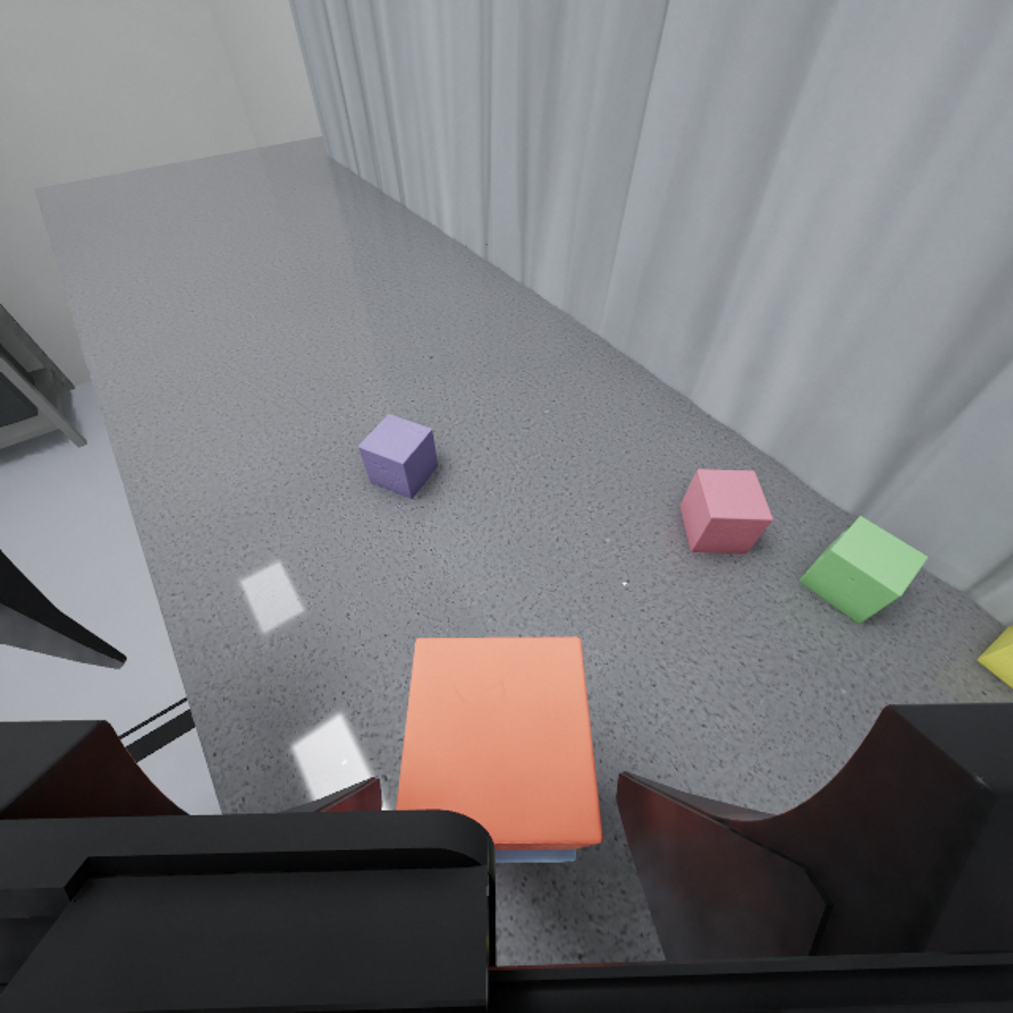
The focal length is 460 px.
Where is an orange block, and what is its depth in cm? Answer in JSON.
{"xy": [535, 789], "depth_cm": 12.6}
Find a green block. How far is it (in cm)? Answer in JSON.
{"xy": [850, 584], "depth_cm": 37.5}
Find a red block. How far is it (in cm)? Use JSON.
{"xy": [719, 504], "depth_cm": 39.6}
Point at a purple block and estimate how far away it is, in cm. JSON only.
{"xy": [398, 469], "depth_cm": 43.7}
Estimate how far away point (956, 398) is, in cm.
35.0
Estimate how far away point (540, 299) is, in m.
0.708
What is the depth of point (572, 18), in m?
0.467
